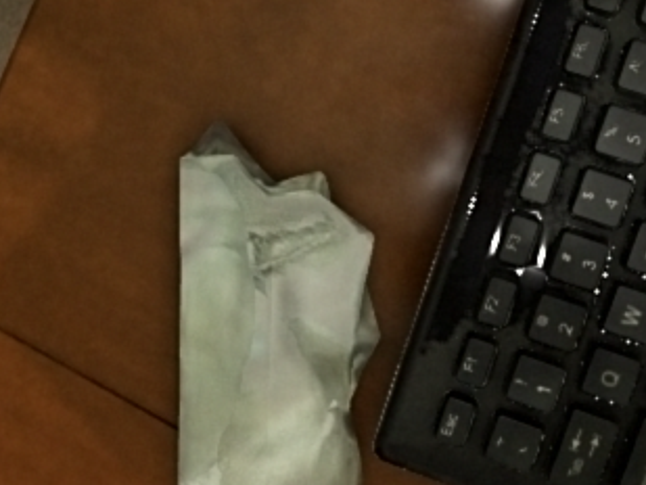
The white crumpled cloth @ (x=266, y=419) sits 30 cm from the camera.
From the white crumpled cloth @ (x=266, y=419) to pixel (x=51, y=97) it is 13 cm.
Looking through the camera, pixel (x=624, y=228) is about 25 cm away.
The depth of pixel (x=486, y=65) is 27 cm.
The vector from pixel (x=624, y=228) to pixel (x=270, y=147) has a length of 11 cm.
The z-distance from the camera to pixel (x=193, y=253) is 29 cm.
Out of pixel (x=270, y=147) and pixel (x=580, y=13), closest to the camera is pixel (x=580, y=13).
